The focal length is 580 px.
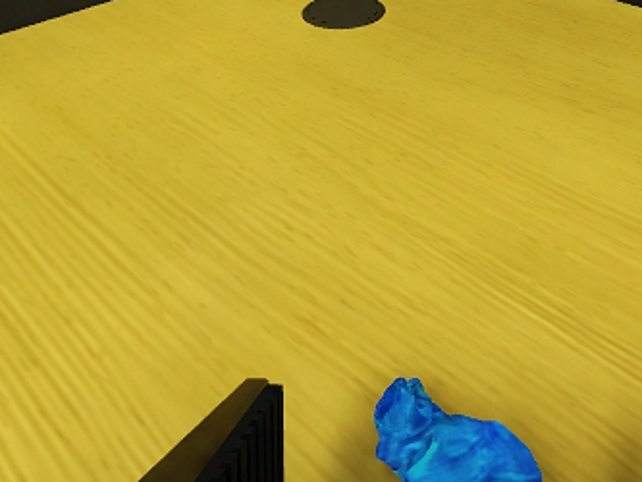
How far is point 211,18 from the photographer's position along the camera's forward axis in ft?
1.354

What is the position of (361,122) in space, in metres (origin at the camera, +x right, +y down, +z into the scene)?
(0.022, -0.062, 0.298)

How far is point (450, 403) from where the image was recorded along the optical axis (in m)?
0.179

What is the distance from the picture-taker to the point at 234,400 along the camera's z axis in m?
0.104

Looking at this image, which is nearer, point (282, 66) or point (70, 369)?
point (70, 369)

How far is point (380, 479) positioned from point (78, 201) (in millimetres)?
184

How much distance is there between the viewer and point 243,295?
22.3 cm

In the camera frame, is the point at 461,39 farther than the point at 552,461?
Yes

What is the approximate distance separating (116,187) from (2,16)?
225 millimetres

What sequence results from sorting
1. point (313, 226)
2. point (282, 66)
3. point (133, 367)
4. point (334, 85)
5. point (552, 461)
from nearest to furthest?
point (552, 461)
point (133, 367)
point (313, 226)
point (334, 85)
point (282, 66)

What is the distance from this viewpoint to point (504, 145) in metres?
0.269

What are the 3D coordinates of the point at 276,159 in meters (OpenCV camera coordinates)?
(-0.019, -0.040, 0.283)

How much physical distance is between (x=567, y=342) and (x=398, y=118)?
0.154 m

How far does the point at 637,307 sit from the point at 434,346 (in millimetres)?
75

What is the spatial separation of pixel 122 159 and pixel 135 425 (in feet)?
0.481

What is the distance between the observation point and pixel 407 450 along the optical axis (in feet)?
0.476

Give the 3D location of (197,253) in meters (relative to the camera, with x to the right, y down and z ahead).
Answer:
(-0.046, 0.004, 0.243)

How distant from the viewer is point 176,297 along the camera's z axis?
0.228 m

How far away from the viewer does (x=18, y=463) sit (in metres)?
0.190

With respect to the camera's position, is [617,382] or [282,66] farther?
[282,66]

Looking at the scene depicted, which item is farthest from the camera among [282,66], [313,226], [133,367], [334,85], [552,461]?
[282,66]

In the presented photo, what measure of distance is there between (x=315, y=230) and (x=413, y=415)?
0.105 metres

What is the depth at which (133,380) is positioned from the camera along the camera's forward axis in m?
0.204
